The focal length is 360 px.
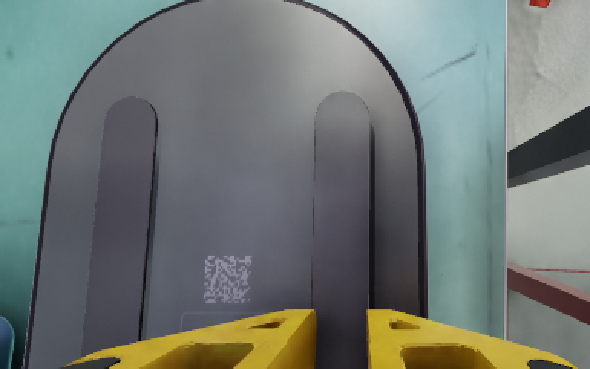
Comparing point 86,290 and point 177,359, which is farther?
point 86,290

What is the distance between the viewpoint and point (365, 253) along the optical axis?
7.7 cm

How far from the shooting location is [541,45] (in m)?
0.803

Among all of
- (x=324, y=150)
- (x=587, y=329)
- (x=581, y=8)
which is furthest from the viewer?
(x=581, y=8)

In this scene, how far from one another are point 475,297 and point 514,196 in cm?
81.7

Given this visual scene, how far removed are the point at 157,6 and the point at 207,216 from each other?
92 millimetres

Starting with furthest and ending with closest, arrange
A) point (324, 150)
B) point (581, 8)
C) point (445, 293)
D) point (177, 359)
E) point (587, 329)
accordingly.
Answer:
point (581, 8) → point (587, 329) → point (445, 293) → point (324, 150) → point (177, 359)

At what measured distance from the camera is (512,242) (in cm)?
76.4

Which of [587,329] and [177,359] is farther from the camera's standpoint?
[587,329]

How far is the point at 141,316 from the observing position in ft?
0.296

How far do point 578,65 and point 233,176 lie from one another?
41.02 inches

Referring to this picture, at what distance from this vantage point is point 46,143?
0.144 meters

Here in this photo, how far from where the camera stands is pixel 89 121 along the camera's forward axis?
10.0 cm

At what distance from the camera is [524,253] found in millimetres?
755

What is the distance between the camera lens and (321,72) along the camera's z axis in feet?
0.292

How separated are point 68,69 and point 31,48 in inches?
0.62

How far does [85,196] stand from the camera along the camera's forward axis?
9.7 cm

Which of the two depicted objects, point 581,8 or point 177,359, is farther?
point 581,8

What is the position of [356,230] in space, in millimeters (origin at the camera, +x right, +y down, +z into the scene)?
(14, 10, 78)

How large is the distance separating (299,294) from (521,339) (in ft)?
2.940

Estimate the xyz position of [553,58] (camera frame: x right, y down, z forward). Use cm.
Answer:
(65.2, -31.8, 79.2)

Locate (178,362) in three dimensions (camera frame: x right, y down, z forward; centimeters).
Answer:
(-1.5, 2.5, 5.7)

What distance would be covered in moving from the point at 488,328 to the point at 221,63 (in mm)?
109
